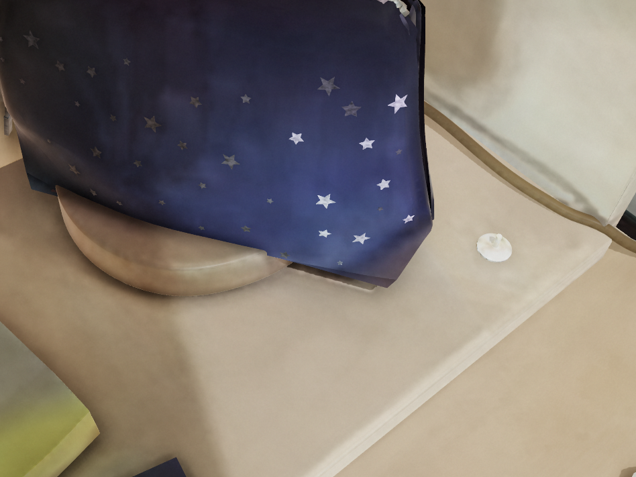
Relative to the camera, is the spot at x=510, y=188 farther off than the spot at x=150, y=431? yes
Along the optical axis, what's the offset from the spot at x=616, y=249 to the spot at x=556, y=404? -6.4 centimetres
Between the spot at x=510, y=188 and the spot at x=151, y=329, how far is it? 20.3 centimetres
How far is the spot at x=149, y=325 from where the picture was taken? 34.1 centimetres
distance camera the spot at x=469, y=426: 34.1 centimetres
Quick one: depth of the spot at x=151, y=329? 34.0 centimetres
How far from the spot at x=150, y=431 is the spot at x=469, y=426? 13.7 centimetres
